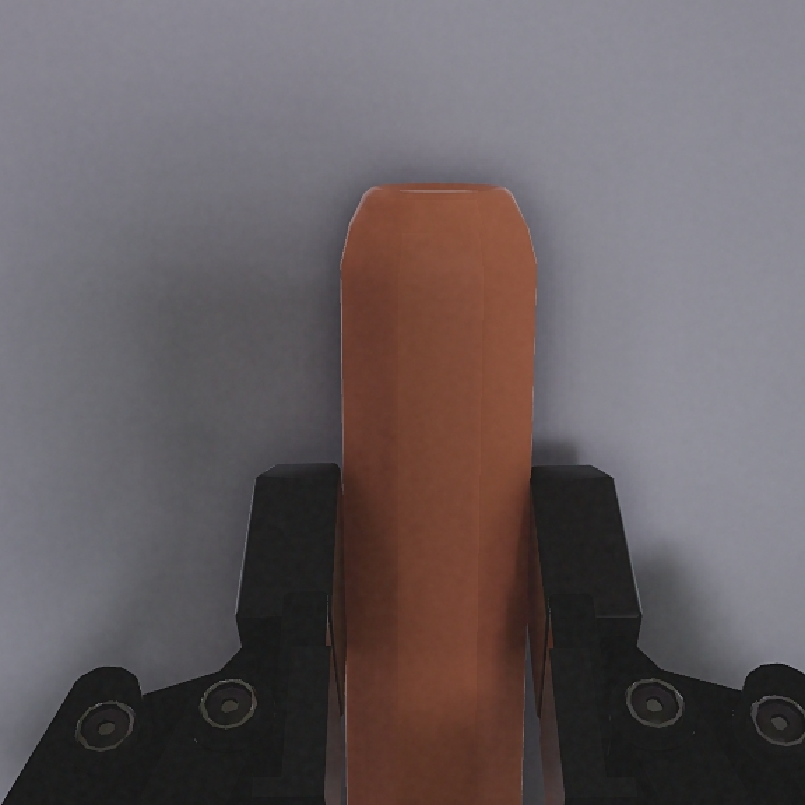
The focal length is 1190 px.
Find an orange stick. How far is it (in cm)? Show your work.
Location: (421, 405)
Edge pixels: (342, 494), (529, 494)
Apparent size = 529 - 342 = 187 px
True size ≈ 1.8 cm
Distance from the camera = focal length · true size / apparent size = 1190 · 1.8 / 187 = 11.5 cm
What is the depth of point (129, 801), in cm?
9.7
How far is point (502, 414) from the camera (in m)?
0.11
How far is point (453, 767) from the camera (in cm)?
12.0
